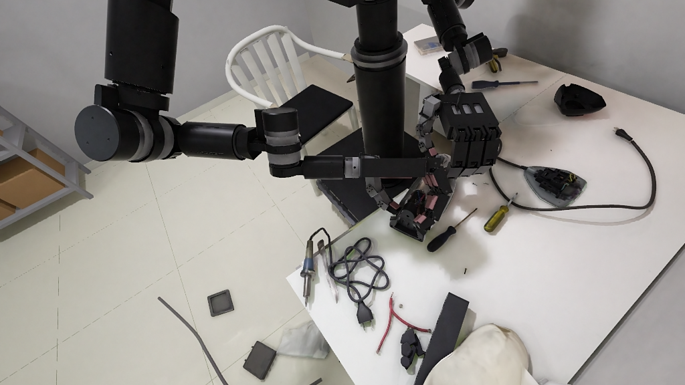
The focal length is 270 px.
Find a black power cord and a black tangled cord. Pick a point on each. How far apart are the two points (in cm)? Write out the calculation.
Black power cord: at (652, 198), depth ≈ 66.5 cm
Black tangled cord: at (364, 313), depth ≈ 60.2 cm
Difference in the image plane ≈ 76.4 cm
Depth difference = 66.5 - 60.2 = 6.3 cm
Total distance = √(difference in the image plane² + depth difference²) = √(76.4² + 6.3²) = 76.7 cm
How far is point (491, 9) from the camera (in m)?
1.201
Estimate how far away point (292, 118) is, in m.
0.514
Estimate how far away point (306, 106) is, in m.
1.642
